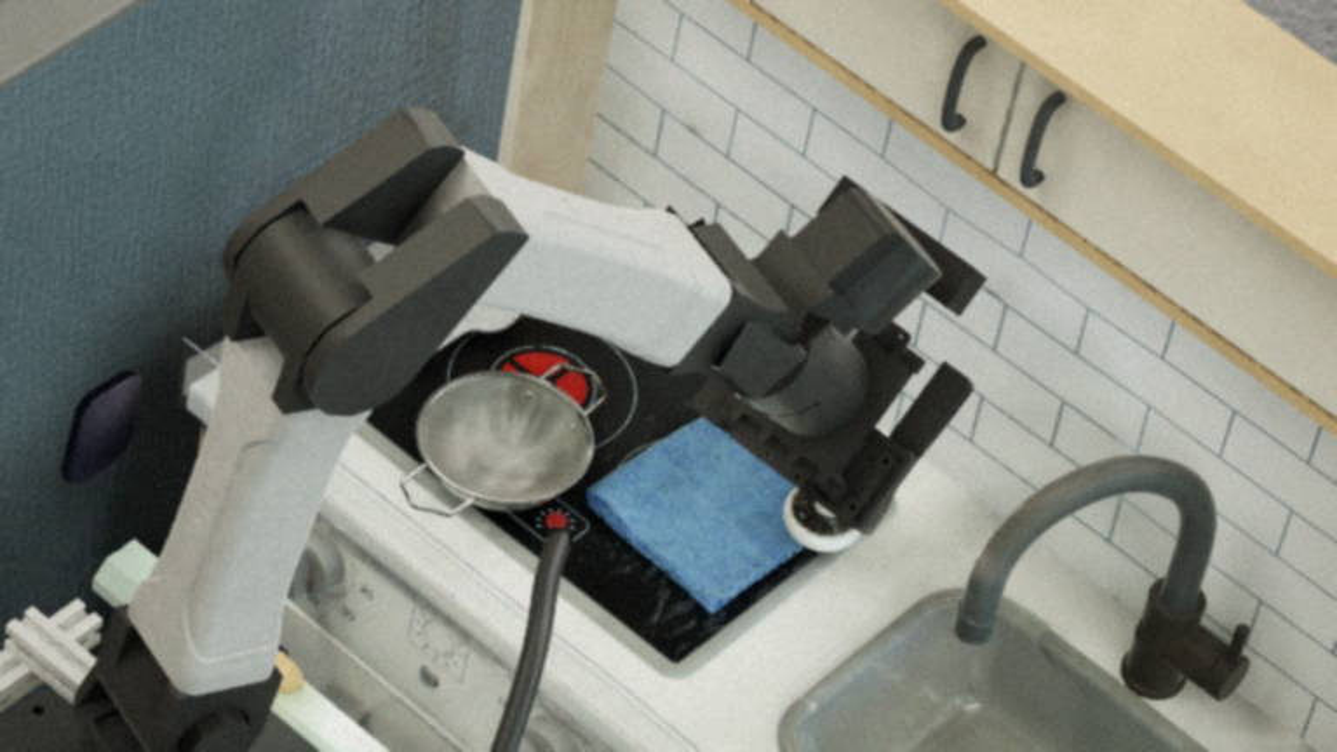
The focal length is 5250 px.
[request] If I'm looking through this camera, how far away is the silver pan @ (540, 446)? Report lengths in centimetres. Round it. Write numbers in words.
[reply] Two hundred ninety-three centimetres.
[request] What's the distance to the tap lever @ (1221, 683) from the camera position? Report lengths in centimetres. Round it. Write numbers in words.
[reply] Two hundred eighty-four centimetres.
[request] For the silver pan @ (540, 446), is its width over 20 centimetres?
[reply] No.
